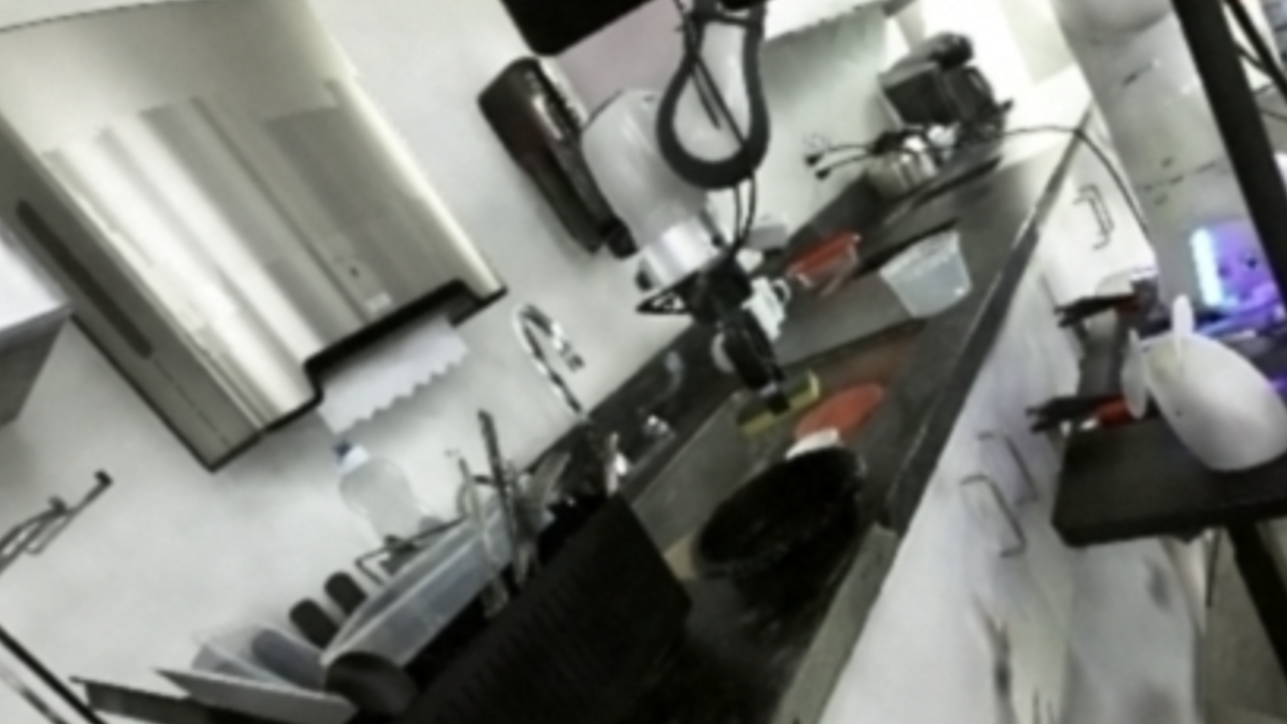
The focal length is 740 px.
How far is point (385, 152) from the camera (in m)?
0.833
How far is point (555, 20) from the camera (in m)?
0.307
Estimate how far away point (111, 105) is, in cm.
64.8
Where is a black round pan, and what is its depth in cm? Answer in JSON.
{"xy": [788, 502], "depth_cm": 73.1}
